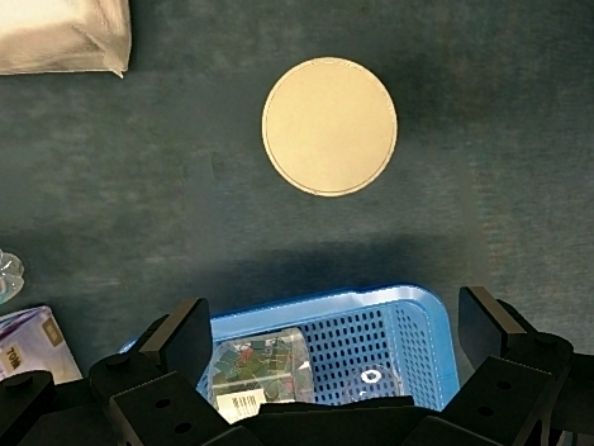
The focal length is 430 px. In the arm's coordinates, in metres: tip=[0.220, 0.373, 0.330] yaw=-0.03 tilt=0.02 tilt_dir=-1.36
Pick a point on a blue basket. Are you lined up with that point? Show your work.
Blue basket: pixel (447, 378)
Going straight down, the gripper lands at: (332, 192)
Offset right in the picture ~ 0.086 m
Offset up in the picture ~ -0.137 m
Picture right, in the arm's axes = (cos(yaw), sin(yaw)) = (cos(-0.03), sin(-0.03)) = (1.000, -0.030)
Picture up, in the arm's axes = (-sin(yaw), cos(yaw)) = (0.030, 1.000)
Move = offset right * picture right + offset up * picture up = 0.086 * (1.000, -0.030) + (-0.137) * (0.030, 1.000) = (0.082, -0.140) m
New position = tip + move = (0.220, 0.373) + (0.082, -0.140) = (0.302, 0.233) m
Length of the move = sqrt(0.082**2 + (-0.140)**2) = 0.162 m
Lined up (within 0.02 m)? 0.162 >= 0.02, so no
